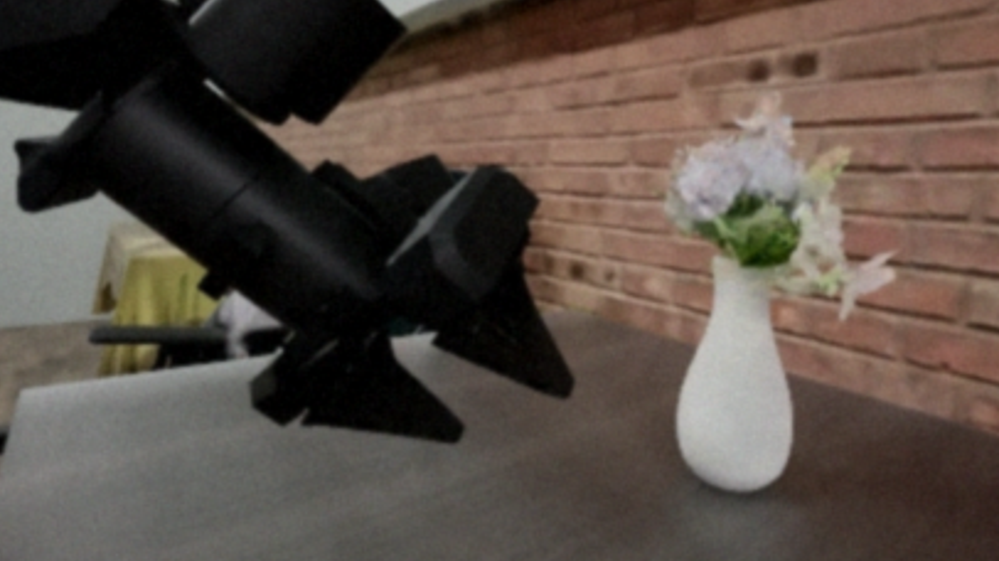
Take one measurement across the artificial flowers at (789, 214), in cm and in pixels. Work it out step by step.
True span: about 17.1 cm
Edge pixels: (713, 141), (870, 292)
Span in the image = sqrt((870 - 713)^2 + (292 - 141)^2) = 218 px
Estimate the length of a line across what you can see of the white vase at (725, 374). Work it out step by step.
True span: about 8.6 cm
Edge pixels: (687, 374), (784, 374)
Span in the image = 784 - 687 = 97 px
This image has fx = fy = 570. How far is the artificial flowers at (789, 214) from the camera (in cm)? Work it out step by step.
Depth = focal length * true span / span in the image = 570 * 17.1 / 218 = 44.7 cm
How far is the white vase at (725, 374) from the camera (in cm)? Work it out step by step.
Depth = focal length * true span / span in the image = 570 * 8.6 / 97 = 50.5 cm
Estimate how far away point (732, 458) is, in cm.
48.7
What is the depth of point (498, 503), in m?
0.468
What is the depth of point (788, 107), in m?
0.833
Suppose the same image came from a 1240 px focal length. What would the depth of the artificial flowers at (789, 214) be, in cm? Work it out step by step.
Depth = focal length * true span / span in the image = 1240 * 17.1 / 218 = 97.3 cm
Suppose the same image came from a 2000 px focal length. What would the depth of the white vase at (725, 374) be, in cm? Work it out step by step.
Depth = focal length * true span / span in the image = 2000 * 8.6 / 97 = 177.3 cm
